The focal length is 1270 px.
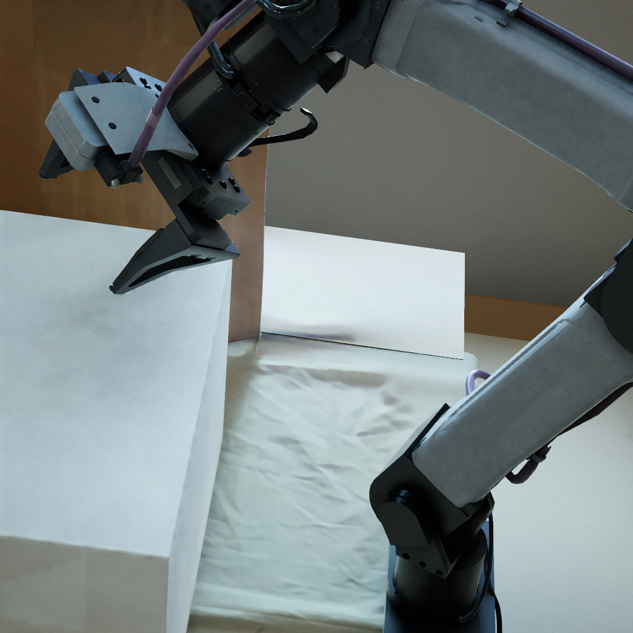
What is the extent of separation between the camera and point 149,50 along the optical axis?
1029mm

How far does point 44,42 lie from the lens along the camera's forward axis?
987 mm

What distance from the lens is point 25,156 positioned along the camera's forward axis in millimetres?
1042

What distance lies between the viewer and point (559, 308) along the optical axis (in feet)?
8.15

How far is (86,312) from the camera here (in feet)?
3.00

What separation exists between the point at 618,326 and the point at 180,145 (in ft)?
0.92

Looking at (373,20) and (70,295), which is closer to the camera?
(373,20)

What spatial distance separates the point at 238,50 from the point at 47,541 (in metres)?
0.31

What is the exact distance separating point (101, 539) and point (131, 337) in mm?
192

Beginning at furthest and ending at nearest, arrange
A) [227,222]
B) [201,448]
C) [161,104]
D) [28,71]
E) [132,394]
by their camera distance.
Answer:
1. [227,222]
2. [28,71]
3. [201,448]
4. [132,394]
5. [161,104]

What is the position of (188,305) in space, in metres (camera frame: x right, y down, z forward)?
(-0.094, -0.008, 0.931)

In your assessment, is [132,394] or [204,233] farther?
[132,394]

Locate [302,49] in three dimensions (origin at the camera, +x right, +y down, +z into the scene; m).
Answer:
(-0.008, -0.154, 0.729)

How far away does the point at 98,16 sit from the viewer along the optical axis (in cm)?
99.3

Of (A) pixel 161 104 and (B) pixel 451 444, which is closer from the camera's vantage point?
(A) pixel 161 104

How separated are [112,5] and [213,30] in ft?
1.24

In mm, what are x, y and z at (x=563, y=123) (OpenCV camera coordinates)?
(133, -104, 685)

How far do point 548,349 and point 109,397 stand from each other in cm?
29.0

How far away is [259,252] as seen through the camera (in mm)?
1198

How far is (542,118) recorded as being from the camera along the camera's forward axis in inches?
27.21

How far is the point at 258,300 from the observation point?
1.23 metres

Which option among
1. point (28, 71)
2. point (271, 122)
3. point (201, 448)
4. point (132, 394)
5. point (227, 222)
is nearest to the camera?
point (271, 122)

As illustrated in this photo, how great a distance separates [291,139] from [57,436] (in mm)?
244
